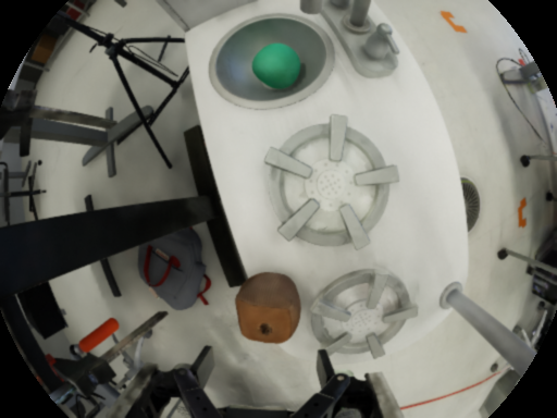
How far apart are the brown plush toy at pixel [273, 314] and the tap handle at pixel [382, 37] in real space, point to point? Roughly 30.0 centimeters in a straight line.
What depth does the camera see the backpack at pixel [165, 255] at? Roughly 69.7 centimeters.
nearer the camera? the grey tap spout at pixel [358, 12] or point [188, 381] Point [188, 381], by the look of it.
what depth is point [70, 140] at I'd say 52.3 centimeters.
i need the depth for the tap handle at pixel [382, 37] Estimated at 13.8 centimeters.
